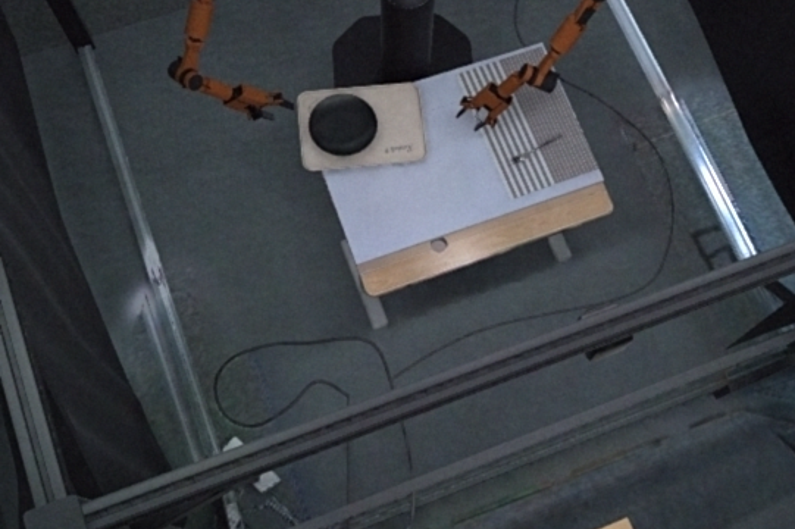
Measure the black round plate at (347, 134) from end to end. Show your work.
Actual span ≈ 20.7 cm
Opposite edges: (308, 124), (377, 124)
Span in the image = 377 − 308 = 69 px
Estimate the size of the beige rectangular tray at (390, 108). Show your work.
Actual span ≈ 37.5 cm
Opposite edges: (299, 132), (423, 121)
Span in the image = √((423 − 299)² + (132 − 121)²) = 124 px
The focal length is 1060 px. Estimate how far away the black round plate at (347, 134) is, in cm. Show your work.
Depth = focal length × actual span ÷ span in the image = 1060 × 20.7 ÷ 69 = 318.0 cm
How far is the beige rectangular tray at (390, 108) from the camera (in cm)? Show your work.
Depth = focal length × actual span ÷ span in the image = 1060 × 37.5 ÷ 124 = 320.6 cm
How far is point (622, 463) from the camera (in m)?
3.565
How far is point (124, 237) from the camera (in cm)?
367.9
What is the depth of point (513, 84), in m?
2.886
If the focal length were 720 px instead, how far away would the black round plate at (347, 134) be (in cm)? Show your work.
Depth = focal length × actual span ÷ span in the image = 720 × 20.7 ÷ 69 = 216.0 cm
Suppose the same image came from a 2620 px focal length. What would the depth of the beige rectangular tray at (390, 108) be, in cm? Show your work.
Depth = focal length × actual span ÷ span in the image = 2620 × 37.5 ÷ 124 = 792.3 cm
